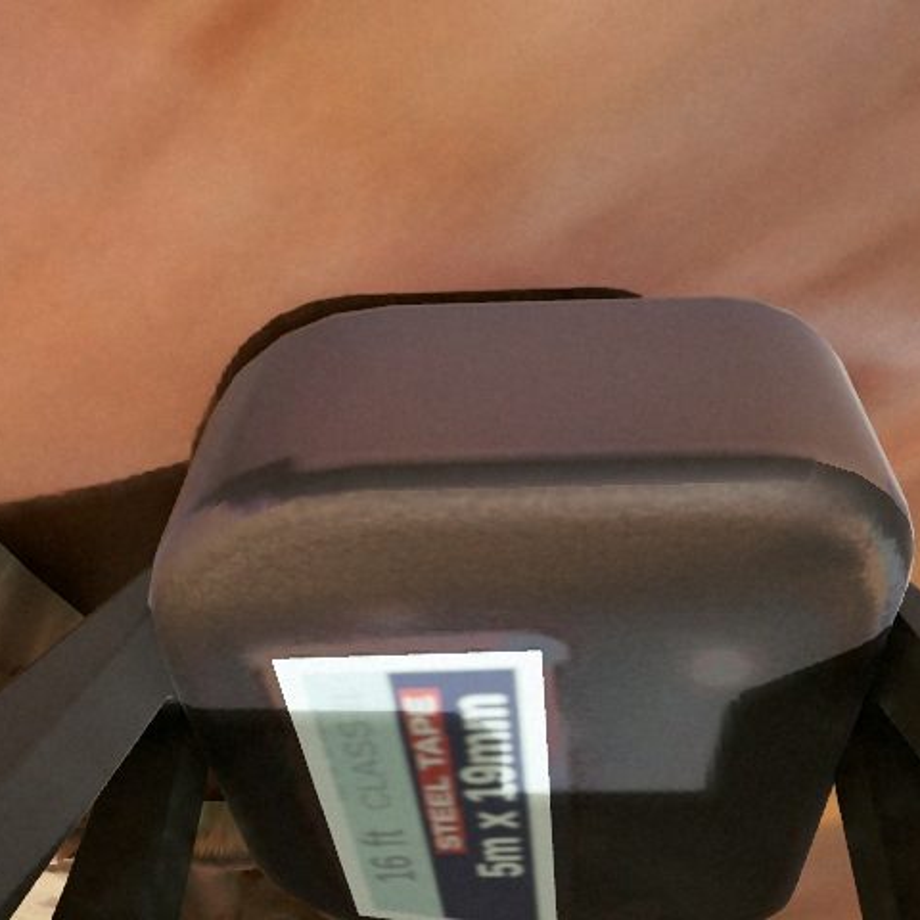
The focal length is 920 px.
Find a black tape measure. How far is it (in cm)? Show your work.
Position in the image: (455, 621)
Opposite edges: (149, 607), (898, 607)
Span in the image = 898 - 149 = 749 px
True span ≈ 6.3 cm
Distance = focal length × true span / span in the image = 920 × 6.3 / 749 = 7.7 cm
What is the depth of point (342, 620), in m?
0.077
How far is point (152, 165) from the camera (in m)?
0.109
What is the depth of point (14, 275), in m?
0.118
